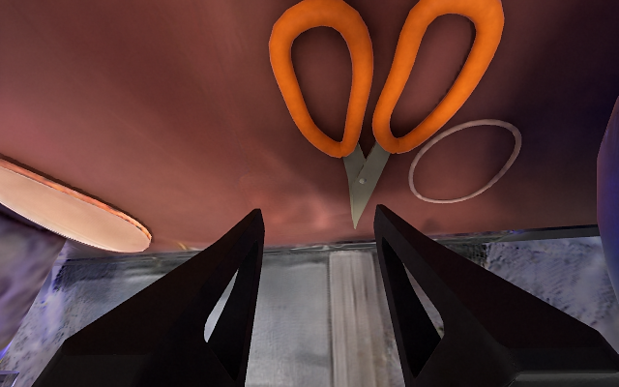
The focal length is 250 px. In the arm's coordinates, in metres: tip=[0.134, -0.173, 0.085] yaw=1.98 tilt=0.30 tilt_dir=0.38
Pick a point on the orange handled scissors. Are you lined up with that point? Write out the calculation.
Orange handled scissors: pixel (353, 155)
Where the gripper would land: (317, 146)
Error right in the picture ~ 0.022 m
Error up in the picture ~ -0.014 m
Picture right, in the arm's axes = (cos(yaw), sin(yaw)) = (cos(1.98), sin(1.98)) = (-0.398, 0.917)
Picture up, in the arm's axes = (-sin(yaw), cos(yaw)) = (-0.917, -0.398)
Move = error right * picture right + error up * picture up = 0.022 * (-0.398, 0.917) + (-0.014) * (-0.917, -0.398) = (0.004, 0.026) m
Target = tip + move = (0.134, -0.173) + (0.004, 0.026) = (0.138, -0.147) m
Distance to move = sqrt(0.004**2 + 0.026**2) = 0.026 m
Lined up (within 0.02 m)? 0.026 >= 0.02, so no
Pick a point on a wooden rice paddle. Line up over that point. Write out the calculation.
Wooden rice paddle: pixel (52, 209)
Where the gripper would land: (317, 146)
Error right in the picture ~ -0.210 m
Error up in the picture ~ -0.057 m
Picture right, in the arm's axes = (cos(yaw), sin(yaw)) = (cos(1.98), sin(1.98)) = (-0.398, 0.917)
Picture up, in the arm's axes = (-sin(yaw), cos(yaw)) = (-0.917, -0.398)
Move = error right * picture right + error up * picture up = -0.210 * (-0.398, 0.917) + (-0.057) * (-0.917, -0.398) = (0.136, -0.170) m
Target = tip + move = (0.134, -0.173) + (0.136, -0.170) = (0.270, -0.343) m
Distance to move = sqrt(0.136**2 + (-0.170)**2) = 0.218 m
Lined up before the move (within 0.02 m)? 0.218 >= 0.02, so no
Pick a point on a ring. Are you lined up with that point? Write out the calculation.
Ring: pixel (507, 124)
Where the gripper would land: (317, 146)
Error right in the picture ~ 0.105 m
Error up in the picture ~ 0.007 m
Picture right, in the arm's axes = (cos(yaw), sin(yaw)) = (cos(1.98), sin(1.98)) = (-0.398, 0.917)
Picture up, in the arm's axes = (-sin(yaw), cos(yaw)) = (-0.917, -0.398)
Move = error right * picture right + error up * picture up = 0.105 * (-0.398, 0.917) + 0.007 * (-0.917, -0.398) = (-0.048, 0.093) m
Target = tip + move = (0.134, -0.173) + (-0.048, 0.093) = (0.086, -0.080) m
Distance to move = sqrt((-0.048)**2 + 0.093**2) = 0.105 m
Lined up (within 0.02 m)? 0.105 >= 0.02, so no
